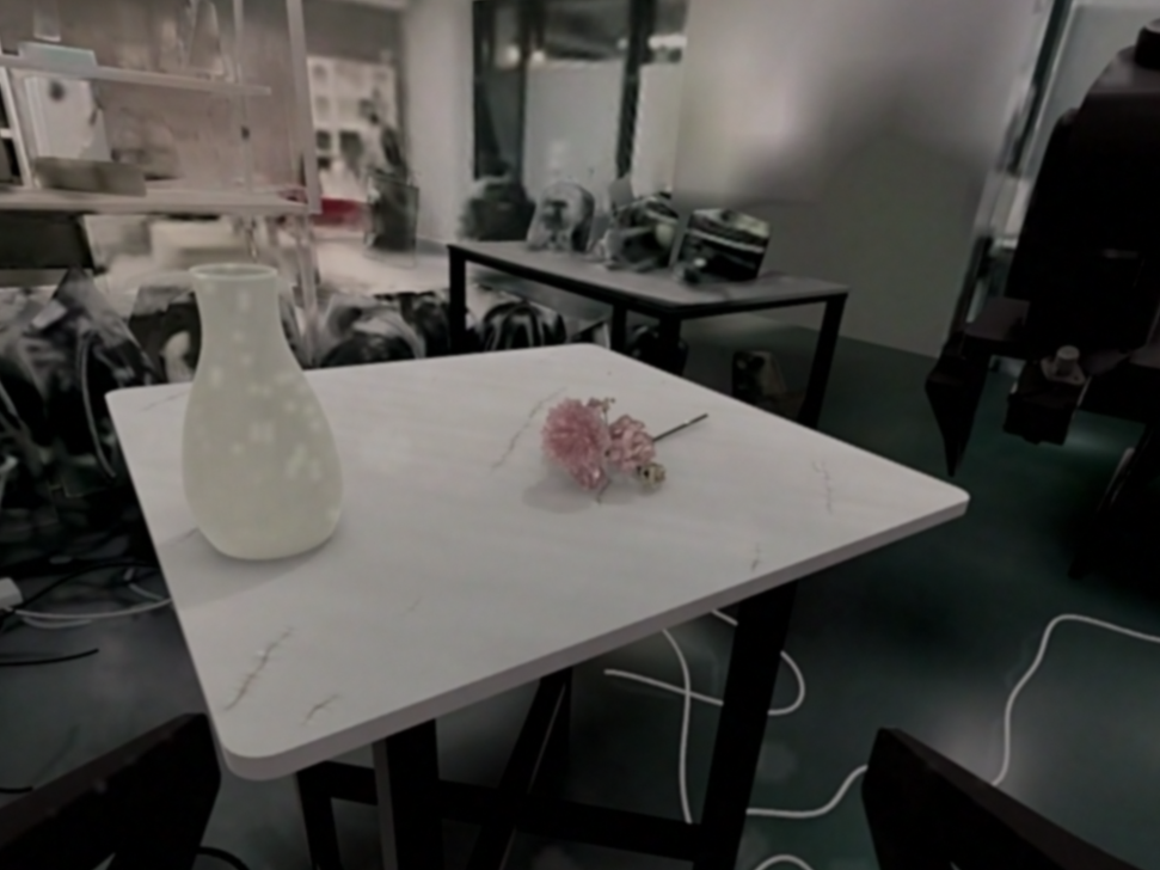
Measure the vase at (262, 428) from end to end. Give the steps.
Physical size ≈ 20.4 cm
Edges: (262, 265), (262, 559)
Size in pixels = 559 - 265 = 294 px
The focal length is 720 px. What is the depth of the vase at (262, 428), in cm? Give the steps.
Distance from the camera = focal length × physical size / size in pixels = 720 × 20.4 / 294 = 50.0 cm
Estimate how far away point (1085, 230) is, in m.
0.349
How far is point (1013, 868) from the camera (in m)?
0.079
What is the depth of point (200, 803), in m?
0.104
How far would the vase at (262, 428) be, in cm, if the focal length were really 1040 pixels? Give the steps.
Distance from the camera = focal length × physical size / size in pixels = 1040 × 20.4 / 294 = 72.2 cm
